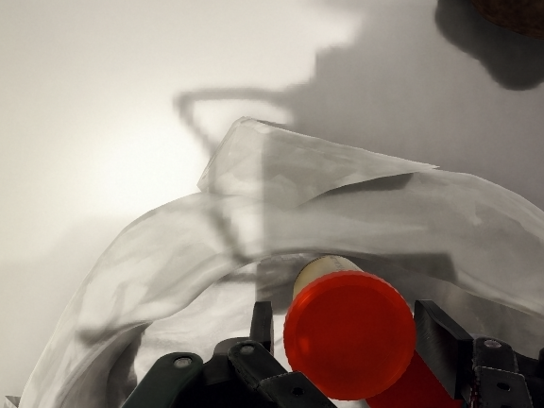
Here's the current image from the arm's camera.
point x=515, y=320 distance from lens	7.5 in
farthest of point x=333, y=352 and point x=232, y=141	point x=232, y=141
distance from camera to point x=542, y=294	5.2 in
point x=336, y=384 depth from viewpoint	5.9 in
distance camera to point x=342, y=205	5.4 in
